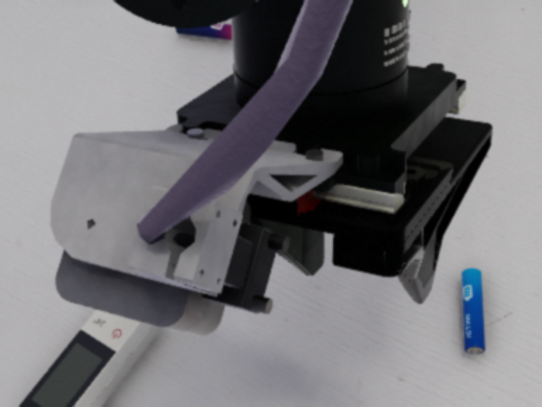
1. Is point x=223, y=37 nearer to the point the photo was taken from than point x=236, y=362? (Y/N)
N.
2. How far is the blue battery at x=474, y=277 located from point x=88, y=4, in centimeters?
34.9 centimetres.
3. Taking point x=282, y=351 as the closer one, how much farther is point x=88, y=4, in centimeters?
18.1 centimetres.
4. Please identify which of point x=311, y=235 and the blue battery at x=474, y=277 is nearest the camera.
Point x=311, y=235.
